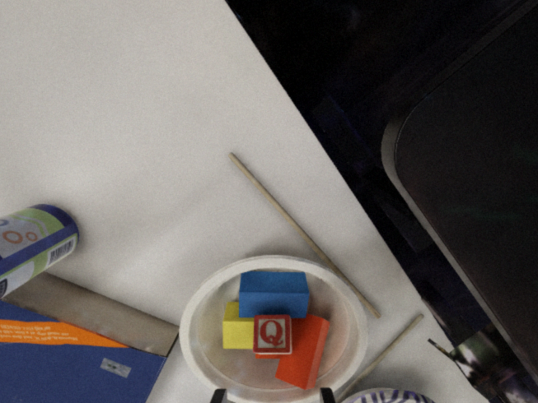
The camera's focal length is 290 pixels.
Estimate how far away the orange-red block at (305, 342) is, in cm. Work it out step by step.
Real size ~ 6.0 cm
Opposite edges: (293, 384), (313, 315)
Size in the image = sqrt((313 - 293)**2 + (384 - 315)**2) = 72 px
Distance from the camera = focal length * real size / size in the image = 290 * 6.0 / 72 = 24.2 cm
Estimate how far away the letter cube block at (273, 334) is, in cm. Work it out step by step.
Real size ~ 3.1 cm
Opposite edges: (253, 334), (291, 334)
Size in the image = 291 - 253 = 38 px
Distance from the camera = focal length * real size / size in the image = 290 * 3.1 / 38 = 23.7 cm
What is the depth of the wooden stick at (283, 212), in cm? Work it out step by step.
Real size ~ 21.7 cm
Opposite edges: (229, 153), (379, 318)
Size in the image = sqrt((379 - 229)**2 + (318 - 153)**2) = 223 px
Distance from the camera = focal length * real size / size in the image = 290 * 21.7 / 223 = 28.2 cm
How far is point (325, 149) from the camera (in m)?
0.972
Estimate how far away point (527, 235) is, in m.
0.119
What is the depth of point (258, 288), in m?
0.249
